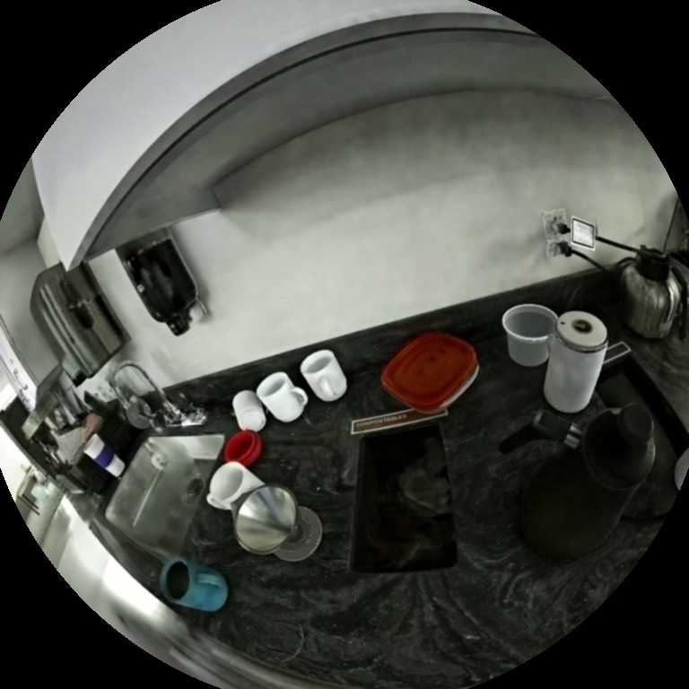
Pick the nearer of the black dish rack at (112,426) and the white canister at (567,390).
the white canister

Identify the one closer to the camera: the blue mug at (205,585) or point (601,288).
the blue mug at (205,585)

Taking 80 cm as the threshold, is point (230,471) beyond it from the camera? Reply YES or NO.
NO

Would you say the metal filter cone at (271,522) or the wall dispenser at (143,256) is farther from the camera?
the wall dispenser

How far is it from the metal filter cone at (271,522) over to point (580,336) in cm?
51.7 cm

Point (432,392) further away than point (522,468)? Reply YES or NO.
YES

